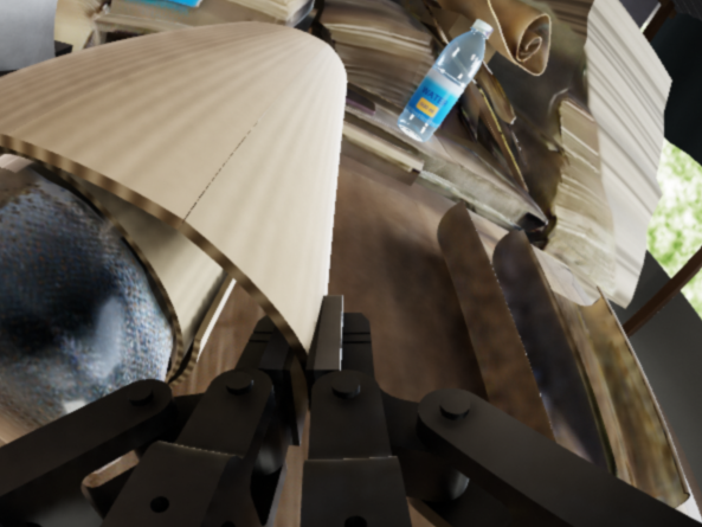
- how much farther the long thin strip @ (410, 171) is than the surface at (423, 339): 9.6 in
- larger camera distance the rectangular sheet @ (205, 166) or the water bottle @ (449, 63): the water bottle
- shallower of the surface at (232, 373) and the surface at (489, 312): the surface at (232, 373)
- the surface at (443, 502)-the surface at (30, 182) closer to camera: the surface at (443, 502)
